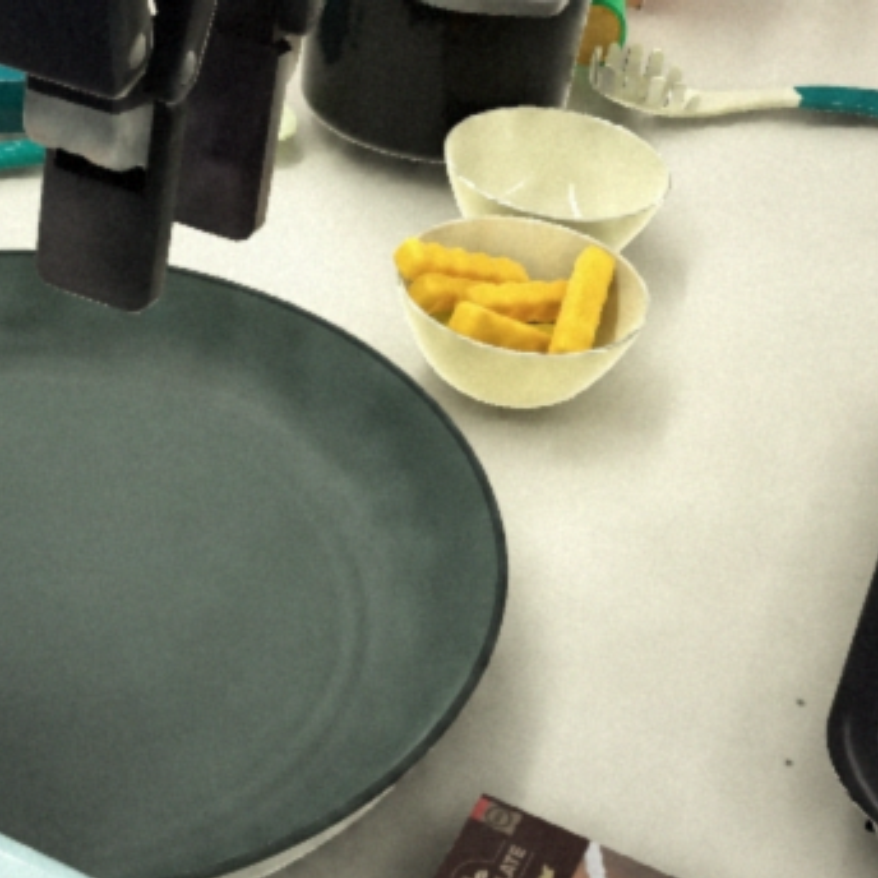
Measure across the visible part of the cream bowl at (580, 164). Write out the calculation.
Real span ≈ 8.2 cm
Edge pixels: (444, 146), (666, 198)
Span in pixels = √((666 − 444)² + (198 − 146)²) = 228 px
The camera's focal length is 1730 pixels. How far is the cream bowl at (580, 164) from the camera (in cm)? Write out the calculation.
Depth = focal length × real span ÷ span in pixels = 1730 × 8.2 ÷ 228 = 62.2 cm
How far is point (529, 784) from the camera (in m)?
0.44
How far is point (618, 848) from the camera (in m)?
0.43
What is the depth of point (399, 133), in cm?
65.8
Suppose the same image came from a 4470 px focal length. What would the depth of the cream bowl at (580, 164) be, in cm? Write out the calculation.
Depth = focal length × real span ÷ span in pixels = 4470 × 8.2 ÷ 228 = 160.8 cm
